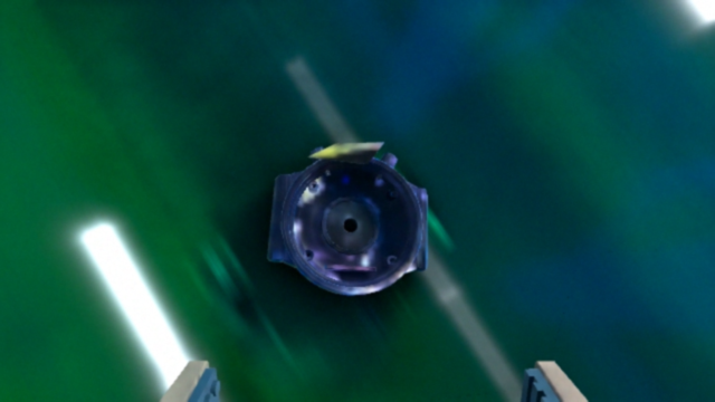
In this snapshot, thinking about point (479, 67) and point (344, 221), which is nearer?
point (344, 221)

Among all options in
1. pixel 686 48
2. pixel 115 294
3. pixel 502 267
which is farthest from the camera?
pixel 686 48

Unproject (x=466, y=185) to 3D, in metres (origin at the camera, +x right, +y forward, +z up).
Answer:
(0.039, 0.147, 0.005)

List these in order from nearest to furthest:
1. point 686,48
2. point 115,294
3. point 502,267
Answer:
point 115,294, point 502,267, point 686,48

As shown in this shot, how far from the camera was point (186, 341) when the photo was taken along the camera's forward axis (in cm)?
11.8

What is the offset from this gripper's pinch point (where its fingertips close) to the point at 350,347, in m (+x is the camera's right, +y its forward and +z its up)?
(-0.005, 0.025, -0.002)

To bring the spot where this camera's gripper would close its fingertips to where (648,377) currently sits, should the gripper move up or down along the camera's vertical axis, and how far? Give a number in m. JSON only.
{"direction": "down", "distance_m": 0.018}

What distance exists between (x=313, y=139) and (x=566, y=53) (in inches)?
4.50

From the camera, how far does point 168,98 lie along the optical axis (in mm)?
134

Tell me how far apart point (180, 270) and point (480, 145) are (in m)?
0.11

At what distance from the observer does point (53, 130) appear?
125mm

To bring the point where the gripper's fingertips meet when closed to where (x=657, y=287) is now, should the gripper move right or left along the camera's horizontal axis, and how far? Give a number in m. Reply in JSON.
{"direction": "right", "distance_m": 0.108}

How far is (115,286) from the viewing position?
0.12m

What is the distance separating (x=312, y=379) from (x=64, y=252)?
0.264 feet

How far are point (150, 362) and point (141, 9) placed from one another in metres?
0.12

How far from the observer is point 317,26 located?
15.1cm

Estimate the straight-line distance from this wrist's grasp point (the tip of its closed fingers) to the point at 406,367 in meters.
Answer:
0.03

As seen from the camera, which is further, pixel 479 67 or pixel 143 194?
pixel 479 67

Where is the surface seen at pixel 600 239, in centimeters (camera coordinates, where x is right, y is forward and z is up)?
(9.0, 15.2, -1.4)

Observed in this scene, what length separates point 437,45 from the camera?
0.16 meters

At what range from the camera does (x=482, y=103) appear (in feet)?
0.51

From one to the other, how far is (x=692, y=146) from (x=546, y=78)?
6.9 centimetres

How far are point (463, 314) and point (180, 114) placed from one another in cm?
11.4

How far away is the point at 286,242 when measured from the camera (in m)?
0.12

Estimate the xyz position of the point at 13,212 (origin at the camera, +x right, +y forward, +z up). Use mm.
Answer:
(-99, 118, -3)

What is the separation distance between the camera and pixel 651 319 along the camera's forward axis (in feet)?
0.49

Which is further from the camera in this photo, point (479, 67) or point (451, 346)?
point (479, 67)
